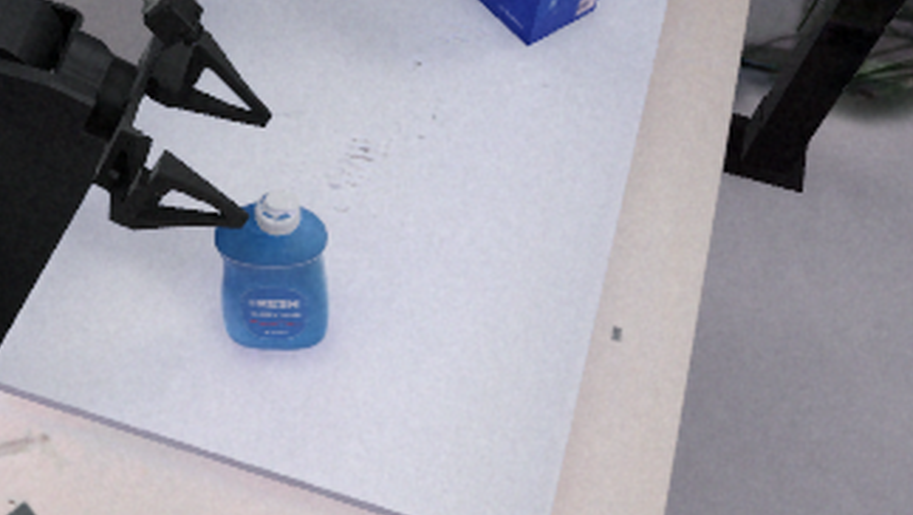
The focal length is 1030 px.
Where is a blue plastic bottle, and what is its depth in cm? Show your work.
Location: (255, 264)
Opposite edges: (221, 278), (327, 273)
Size in the image = sqrt((327 - 221)^2 + (278 - 273)^2) = 106 px
Actual size: about 8.6 cm
Depth = focal length * actual size / size in the image = 1030 * 8.6 / 106 = 83.6 cm
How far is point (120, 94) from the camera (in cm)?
67.5
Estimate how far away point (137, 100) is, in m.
0.668
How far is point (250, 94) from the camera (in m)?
0.751
